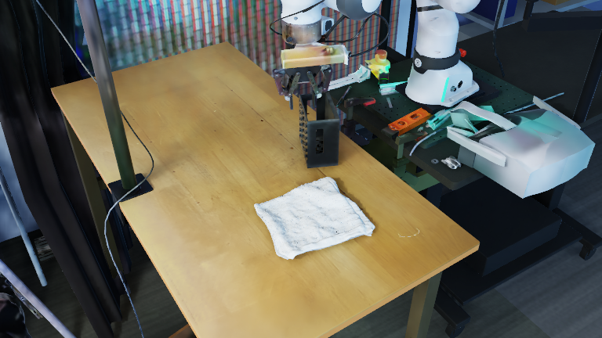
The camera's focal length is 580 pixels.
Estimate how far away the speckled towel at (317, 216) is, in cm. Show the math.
True size ~ 20.5 cm
Opposite edges: (270, 232), (355, 204)
Apparent size = sqrt((355 - 270)**2 + (232 - 204)**2) = 89 px
Distance from the camera = focal length * true size / apparent size = 580 * 20.5 / 89 = 133.6 cm
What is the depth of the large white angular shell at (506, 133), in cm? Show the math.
True size ~ 34.6 cm
Opposite edges: (457, 105), (575, 174)
Apparent size = sqrt((575 - 457)**2 + (174 - 105)**2) = 137 px
Distance from the camera = focal length * true size / apparent size = 580 * 34.6 / 137 = 146.5 cm
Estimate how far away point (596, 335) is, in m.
2.055
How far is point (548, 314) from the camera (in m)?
2.128
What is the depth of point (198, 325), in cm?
105.0
